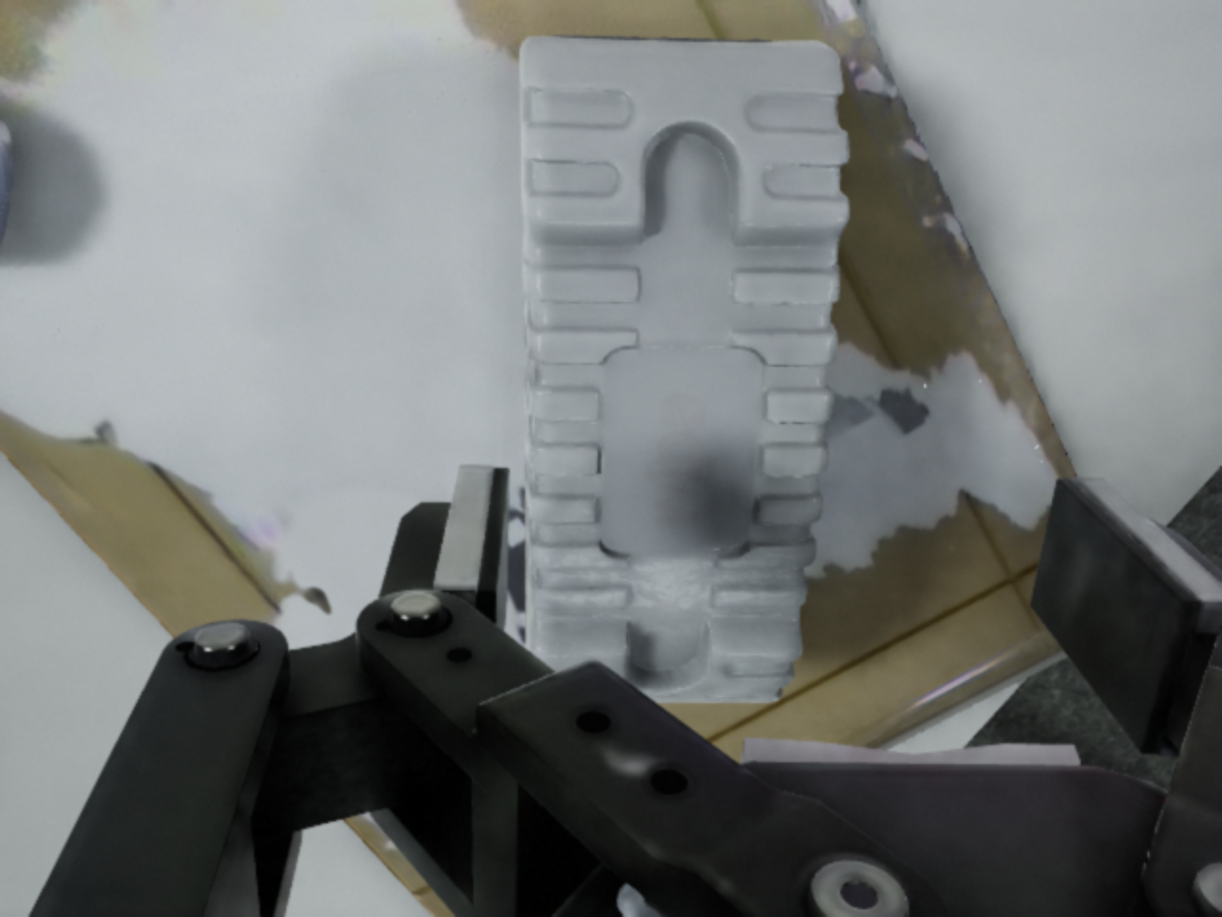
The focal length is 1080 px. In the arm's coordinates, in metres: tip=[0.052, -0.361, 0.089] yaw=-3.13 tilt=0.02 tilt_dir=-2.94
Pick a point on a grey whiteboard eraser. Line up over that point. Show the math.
Grey whiteboard eraser: pixel (728, 239)
Where the gripper would land: (737, 435)
Offset right in the picture ≈ -0.004 m
Offset up in the picture ≈ 0.034 m
Picture right, in the arm's axes = (cos(yaw), sin(yaw)) = (cos(-3.13), sin(-3.13)) = (-1.000, -0.012)
Picture up, in the arm's axes = (-sin(yaw), cos(yaw)) = (0.012, -1.000)
Move = offset right * picture right + offset up * picture up = -0.004 * (-1.000, -0.012) + 0.034 * (0.012, -1.000) = (0.004, -0.034) m
Goal = tip + move = (0.052, -0.361) + (0.004, -0.034) = (0.056, -0.395) m
Length of the move = sqrt(0.004^2 + (-0.034)^2) = 0.034 m
Already lined up (within 0.02 m)? 0.034 >= 0.02, so no
